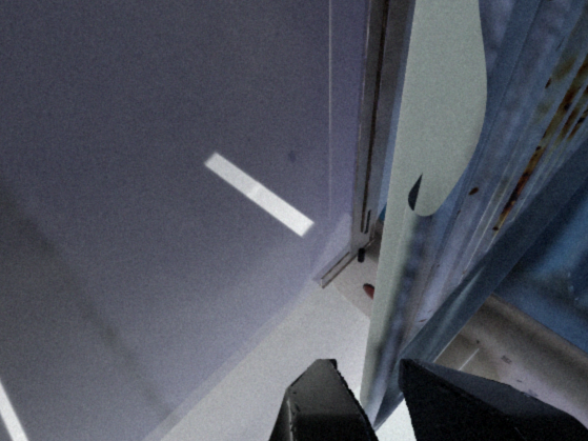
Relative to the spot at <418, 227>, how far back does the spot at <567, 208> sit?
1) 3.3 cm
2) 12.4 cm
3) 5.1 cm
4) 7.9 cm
2
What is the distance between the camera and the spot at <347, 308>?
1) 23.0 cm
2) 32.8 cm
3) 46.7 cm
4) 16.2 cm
2
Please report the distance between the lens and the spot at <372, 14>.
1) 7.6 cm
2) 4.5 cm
1
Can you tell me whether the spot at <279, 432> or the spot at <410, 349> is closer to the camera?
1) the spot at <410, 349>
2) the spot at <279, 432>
2
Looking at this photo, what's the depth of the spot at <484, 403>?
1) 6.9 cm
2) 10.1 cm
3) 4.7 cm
3
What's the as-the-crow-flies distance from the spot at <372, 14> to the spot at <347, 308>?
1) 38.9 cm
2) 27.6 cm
2
